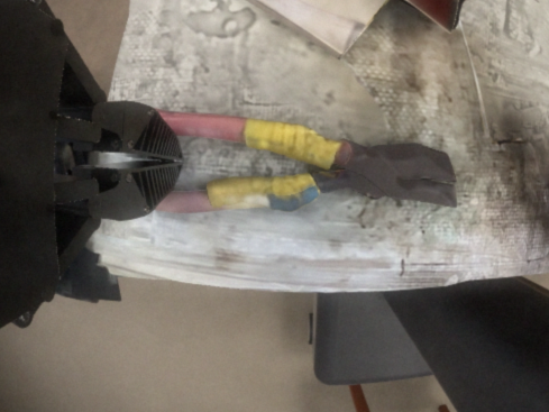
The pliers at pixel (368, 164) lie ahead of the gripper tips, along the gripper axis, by eight millimetres.
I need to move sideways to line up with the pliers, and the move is one hundred nineteen millimetres right.
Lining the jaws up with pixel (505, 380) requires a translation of two hundred seventy-four millimetres right and two hundred eight millimetres down.
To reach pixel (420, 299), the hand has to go right.
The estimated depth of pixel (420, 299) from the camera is four hundred forty-seven millimetres.
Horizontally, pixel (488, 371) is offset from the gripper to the right.
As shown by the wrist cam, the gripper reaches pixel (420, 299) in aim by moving down.
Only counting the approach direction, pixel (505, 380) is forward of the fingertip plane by fifty-seven millimetres.
